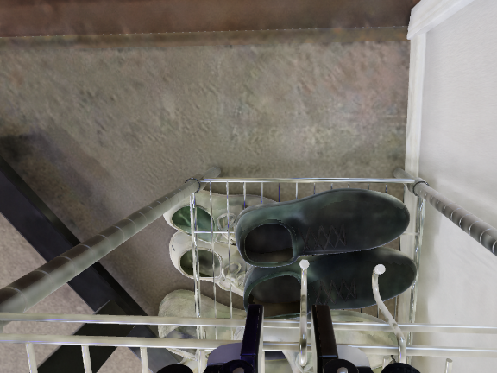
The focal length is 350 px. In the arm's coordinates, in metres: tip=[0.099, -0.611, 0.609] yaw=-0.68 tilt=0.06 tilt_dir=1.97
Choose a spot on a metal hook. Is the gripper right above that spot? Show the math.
Metal hook: at (303, 321)
Spot straight below the gripper: (303, 158)
Offset right in the picture ≈ 0.006 m
Offset up in the picture ≈ -0.009 m
Picture right, in the arm's axes = (cos(yaw), sin(yaw)) = (cos(-0.68), sin(-0.68)) = (0.778, -0.629)
Picture up, in the arm's axes = (-sin(yaw), cos(yaw)) = (0.629, 0.778)
Move = offset right × picture right + offset up × picture up = 0.006 × (0.778, -0.629) + (-0.009) × (0.629, 0.778) = (-0.001, -0.011) m
New position = tip + move = (0.099, -0.611) + (-0.001, -0.011) = (0.098, -0.622) m
Length of the move = √((-0.001)² + (-0.011)²) = 0.011 m
Lined up (within 0.02 m)? 0.011 < 0.02, so yes
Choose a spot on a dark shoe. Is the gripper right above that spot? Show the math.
Dark shoe: at (357, 209)
Spot straight below the gripper: (303, 158)
Offset right in the picture ≈ 0.086 m
Offset up in the picture ≈ -0.051 m
Picture right, in the arm's axes = (cos(yaw), sin(yaw)) = (cos(-0.68), sin(-0.68)) = (0.778, -0.629)
Picture up, in the arm's axes = (-sin(yaw), cos(yaw)) = (0.629, 0.778)
Move = offset right × picture right + offset up × picture up = 0.086 × (0.778, -0.629) + (-0.051) × (0.629, 0.778) = (0.035, -0.094) m
New position = tip + move = (0.099, -0.611) + (0.035, -0.094) = (0.134, -0.705) m
Length of the move = √(0.035² + (-0.094)²) = 0.100 m
Lined up (within 0.02 m)? 0.100 ≥ 0.02, so no
